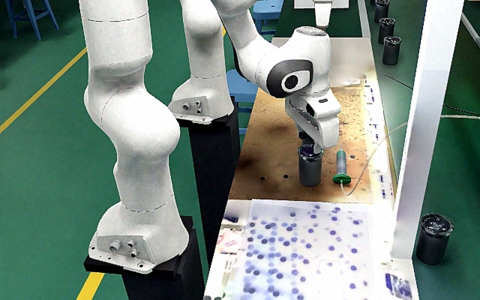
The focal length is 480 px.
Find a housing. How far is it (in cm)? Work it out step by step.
Pixel: (387, 58)
Edge pixels: (390, 65), (393, 36)
Size in the image = sqrt((393 - 390)**2 + (65 - 36)**2) = 29 px
Actual size ~ 10.8 cm
Distance = focal length * actual size / size in the image = 480 * 10.8 / 29 = 178.8 cm
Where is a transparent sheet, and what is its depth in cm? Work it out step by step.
Pixel: (356, 207)
Edge pixels: (252, 200), (368, 209)
Size in the image = sqrt((368 - 252)**2 + (209 - 200)**2) = 116 px
Actual size ~ 28.5 cm
Distance = focal length * actual size / size in the image = 480 * 28.5 / 116 = 117.9 cm
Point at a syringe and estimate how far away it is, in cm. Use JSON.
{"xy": [339, 157], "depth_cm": 129.3}
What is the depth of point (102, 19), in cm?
74.9
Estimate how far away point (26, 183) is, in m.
2.636
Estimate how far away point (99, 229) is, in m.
1.035
